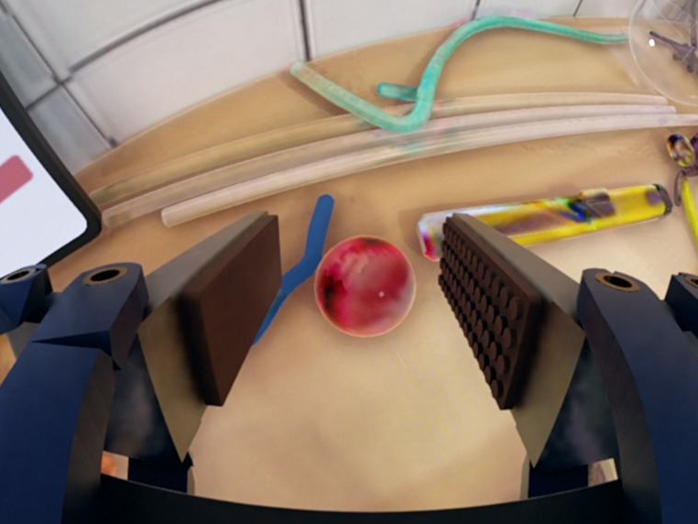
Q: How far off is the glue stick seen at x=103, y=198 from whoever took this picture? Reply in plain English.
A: From the viewpoint of this photo, the glue stick seen at x=103, y=198 is 12.8 cm away.
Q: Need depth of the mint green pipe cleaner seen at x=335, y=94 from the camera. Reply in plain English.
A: Relative to the camera, the mint green pipe cleaner seen at x=335, y=94 sits at a depth of 13.5 cm.
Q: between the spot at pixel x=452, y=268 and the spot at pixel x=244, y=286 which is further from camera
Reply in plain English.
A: Ranking the spot at pixel x=452, y=268 and the spot at pixel x=244, y=286 by depth, the farther comes out as the spot at pixel x=452, y=268.
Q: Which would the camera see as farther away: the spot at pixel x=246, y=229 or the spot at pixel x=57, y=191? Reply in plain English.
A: Of the spot at pixel x=246, y=229 and the spot at pixel x=57, y=191, the more remote from the camera is the spot at pixel x=57, y=191.
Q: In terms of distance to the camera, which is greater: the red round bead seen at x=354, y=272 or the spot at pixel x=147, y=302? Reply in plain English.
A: Of the pair the red round bead seen at x=354, y=272 and the spot at pixel x=147, y=302, the one farther out is the red round bead seen at x=354, y=272.
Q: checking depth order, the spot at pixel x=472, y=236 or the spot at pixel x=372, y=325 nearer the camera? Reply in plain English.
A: Looking at the spot at pixel x=472, y=236 and the spot at pixel x=372, y=325, the camera sits closer to the spot at pixel x=472, y=236.
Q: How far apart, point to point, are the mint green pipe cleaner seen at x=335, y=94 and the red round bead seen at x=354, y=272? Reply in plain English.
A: The mint green pipe cleaner seen at x=335, y=94 and the red round bead seen at x=354, y=272 sit about 8.0 cm from each other.
